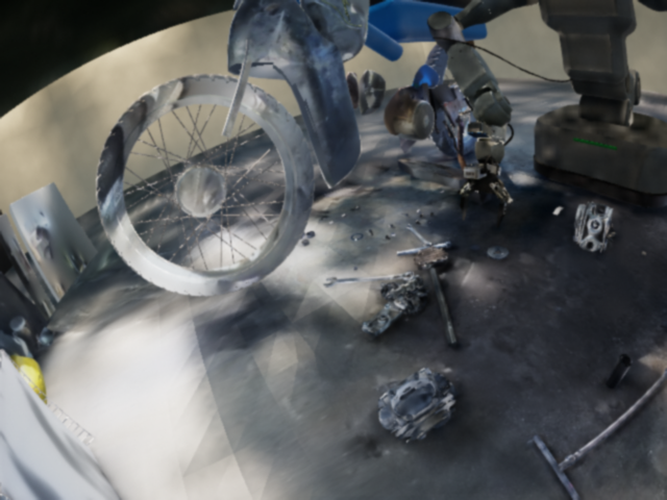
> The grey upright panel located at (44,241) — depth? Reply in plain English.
From the lens, the grey upright panel located at (44,241) is about 1.040 meters away.
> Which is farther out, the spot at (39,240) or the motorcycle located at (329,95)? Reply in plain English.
Of the pair the spot at (39,240) and the motorcycle located at (329,95), the one farther out is the spot at (39,240).
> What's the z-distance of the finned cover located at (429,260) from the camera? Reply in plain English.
In camera coordinates, the finned cover located at (429,260) has a depth of 0.763 meters.
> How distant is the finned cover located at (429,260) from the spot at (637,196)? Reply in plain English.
The distance from the spot at (637,196) to the finned cover located at (429,260) is 0.731 meters.
